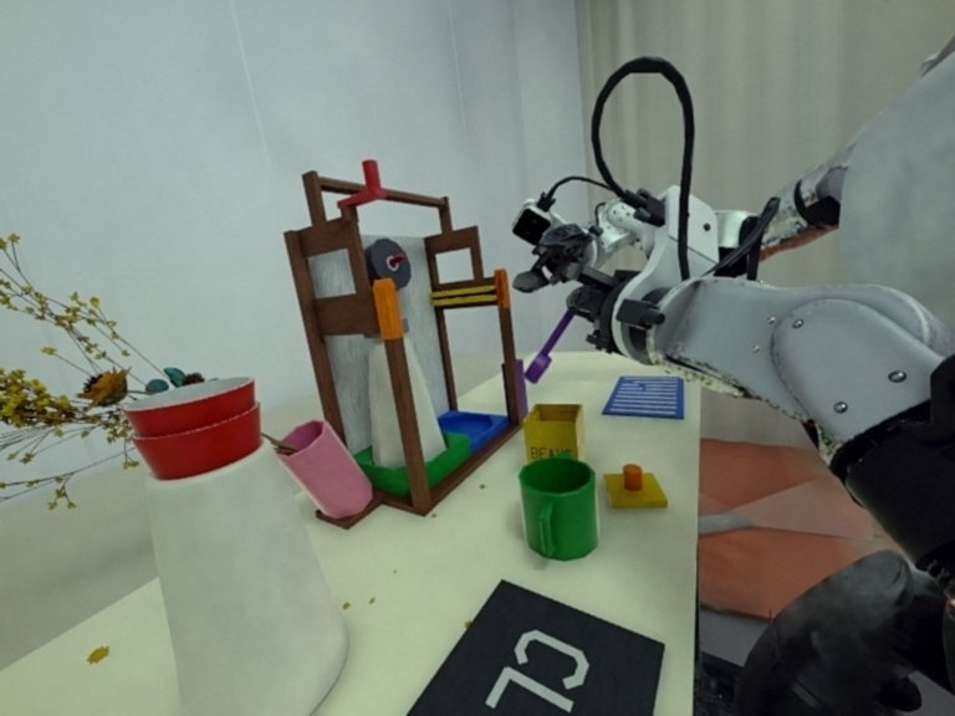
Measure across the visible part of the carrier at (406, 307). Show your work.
Physical span ≈ 35.2 cm
Opposite edges: (398, 509), (411, 192)
Span in the image = sqrt((411 - 398)^2 + (509 - 192)^2) = 317 px
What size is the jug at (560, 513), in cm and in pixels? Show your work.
Physical span ≈ 7.9 cm
Opposite edges: (554, 456), (566, 561)
Span in the image = sqrt((566 - 554)^2 + (561 - 456)^2) = 106 px
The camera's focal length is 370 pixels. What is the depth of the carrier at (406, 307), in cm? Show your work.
Depth = focal length * physical span / span in the image = 370 * 35.2 / 317 = 41.1 cm
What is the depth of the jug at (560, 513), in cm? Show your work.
Depth = focal length * physical span / span in the image = 370 * 7.9 / 106 = 27.6 cm
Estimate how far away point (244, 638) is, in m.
0.178
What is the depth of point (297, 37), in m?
0.850
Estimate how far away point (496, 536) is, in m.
0.312
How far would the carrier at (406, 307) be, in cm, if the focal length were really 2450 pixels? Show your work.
Depth = focal length * physical span / span in the image = 2450 * 35.2 / 317 = 272.1 cm
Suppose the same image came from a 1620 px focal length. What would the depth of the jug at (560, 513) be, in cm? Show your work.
Depth = focal length * physical span / span in the image = 1620 * 7.9 / 106 = 120.7 cm
